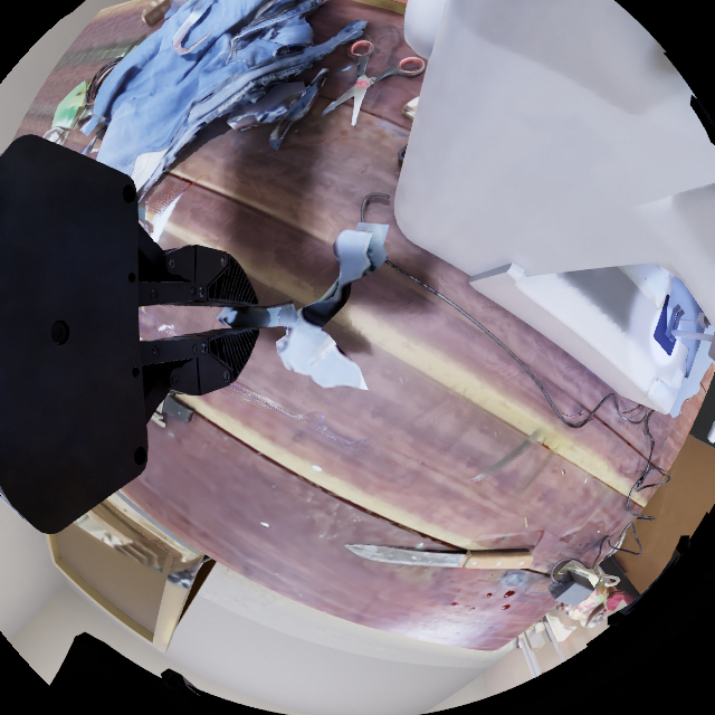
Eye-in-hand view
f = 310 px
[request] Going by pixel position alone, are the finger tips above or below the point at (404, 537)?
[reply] Above.
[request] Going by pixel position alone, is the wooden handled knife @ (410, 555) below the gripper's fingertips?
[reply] Yes.
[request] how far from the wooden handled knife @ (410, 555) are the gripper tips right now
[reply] 32.2 cm.
